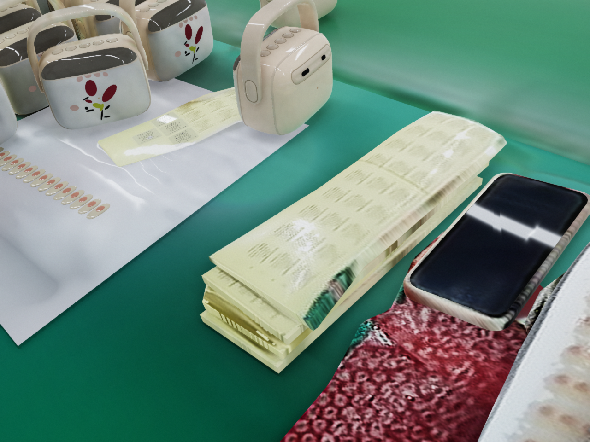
(1) What's the range from the camera to the black phone @ column 493, row 226?
Solution: 20.0 inches
(2) What's the distance from my viewpoint to the yellow label sheet @ column 209, row 121?
Solution: 26.9 inches
(3) For this image, determine the depth of the surface at column 431, row 351.
Solution: 17.2 inches
(4) Please give distance of the black phone @ column 493, row 226 from the surface at column 115, row 152.
Solution: 14.9 inches
(5) Which one's further back, the surface at column 199, row 5 or the surface at column 454, row 254?
Solution: the surface at column 199, row 5
